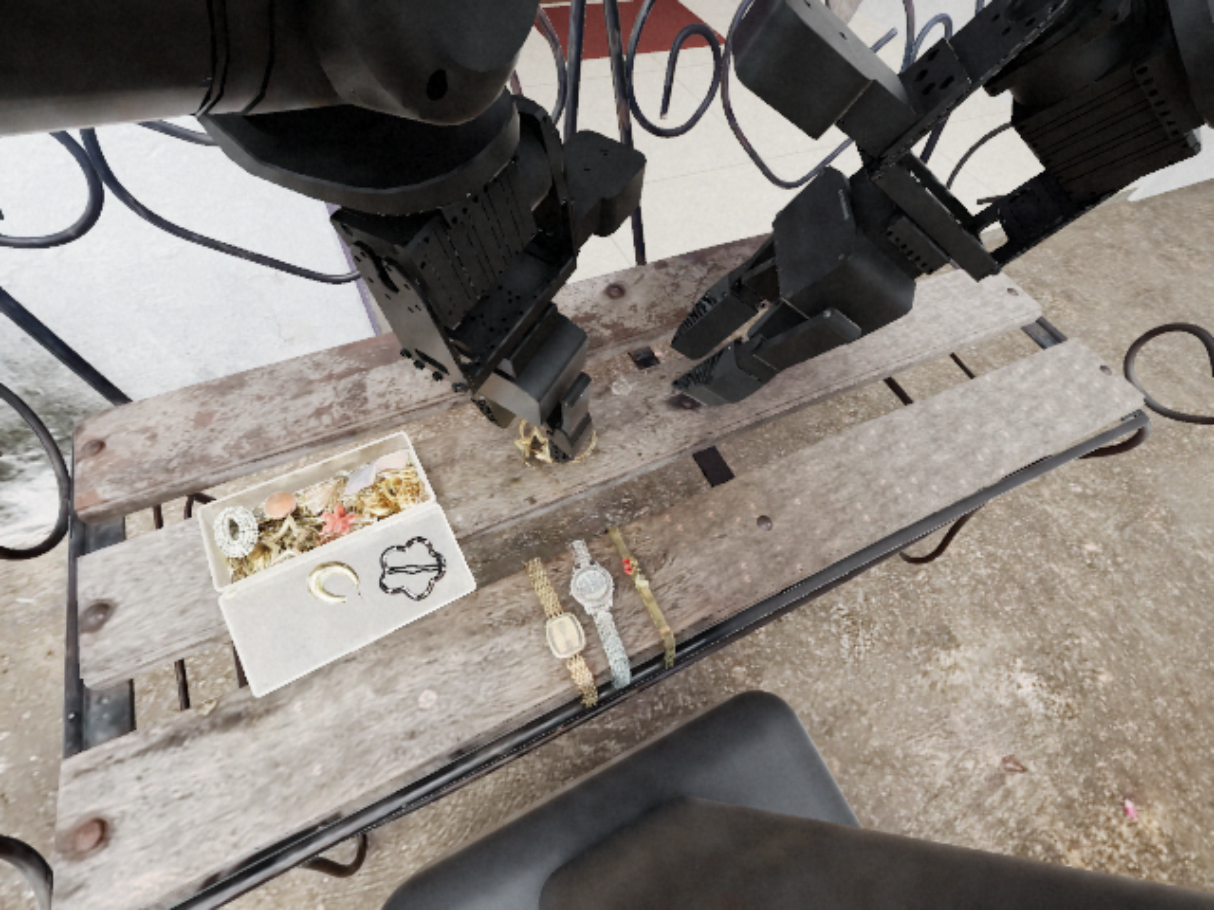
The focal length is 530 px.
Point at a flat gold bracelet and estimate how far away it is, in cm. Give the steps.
Position in the image: (670, 643)
Opposite edges: (614, 525), (673, 663)
Size in pixels = √((673 - 614)² + (663 - 525)²) = 150 px
Actual size ≈ 11.5 cm
Distance = focal length · actual size / size in pixels = 530 · 11.5 / 150 = 40.6 cm
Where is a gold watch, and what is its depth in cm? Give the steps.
Position in the image: (562, 637)
Opposite edges: (533, 559), (591, 706)
Size in pixels = √((591 - 533)² + (706 - 559)²) = 158 px
Actual size ≈ 11.5 cm
Distance = focal length · actual size / size in pixels = 530 · 11.5 / 158 = 38.6 cm
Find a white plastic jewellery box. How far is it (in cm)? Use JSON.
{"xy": [253, 611], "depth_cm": 35.8}
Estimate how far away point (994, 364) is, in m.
1.25
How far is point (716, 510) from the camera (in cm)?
45.6
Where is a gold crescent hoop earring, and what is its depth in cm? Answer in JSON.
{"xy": [315, 577], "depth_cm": 36.7}
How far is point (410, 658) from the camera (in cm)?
37.0
